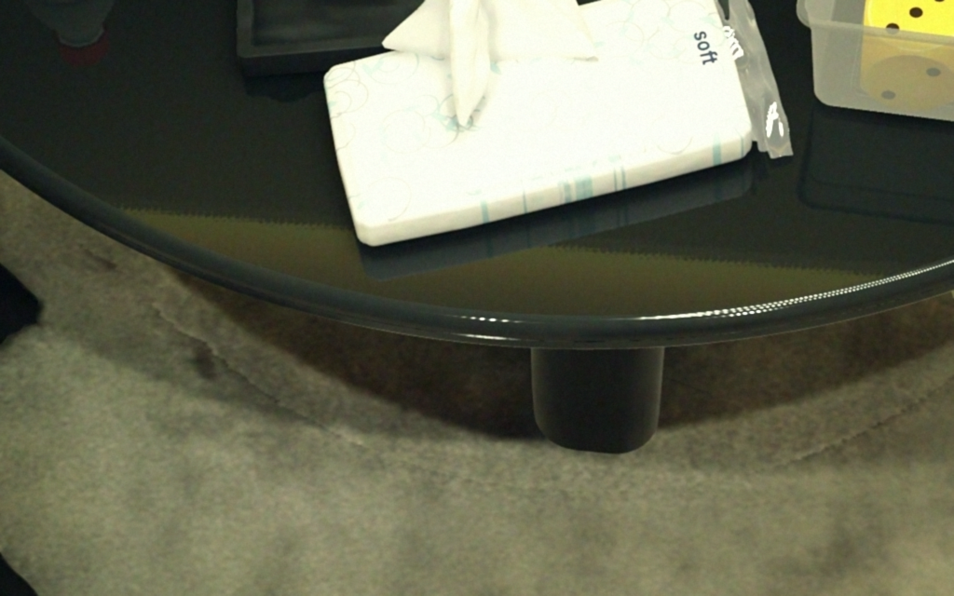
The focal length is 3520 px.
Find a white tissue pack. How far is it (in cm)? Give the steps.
Pixel: (668, 76)
Opposite edges: (333, 139), (763, 43)
Size in pixels = sqrt((763 - 333)**2 + (139 - 43)**2) = 441 px
True size ~ 22.2 cm
Depth = focal length * true size / size in pixels = 3520 * 22.2 / 441 = 177.2 cm
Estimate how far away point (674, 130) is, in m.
1.713
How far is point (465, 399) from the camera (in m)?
2.161
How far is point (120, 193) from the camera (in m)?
1.754
